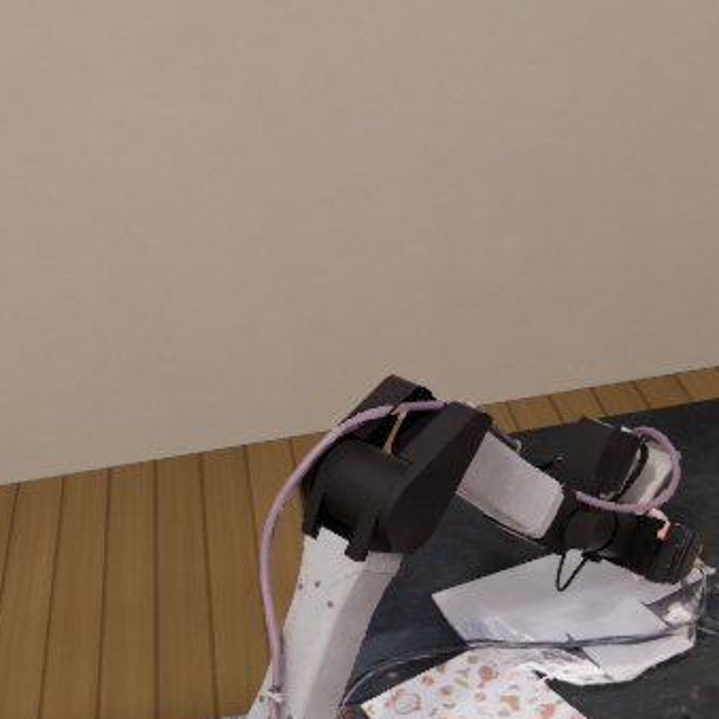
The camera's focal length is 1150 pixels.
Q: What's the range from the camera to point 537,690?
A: 1.13 m
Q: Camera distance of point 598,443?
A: 1.07 m
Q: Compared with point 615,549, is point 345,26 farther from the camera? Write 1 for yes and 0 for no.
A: 1
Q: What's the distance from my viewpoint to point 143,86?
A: 2.42 m
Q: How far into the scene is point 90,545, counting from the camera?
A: 2.57 m
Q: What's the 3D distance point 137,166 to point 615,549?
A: 1.64 m
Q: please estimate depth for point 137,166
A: 2.50 m
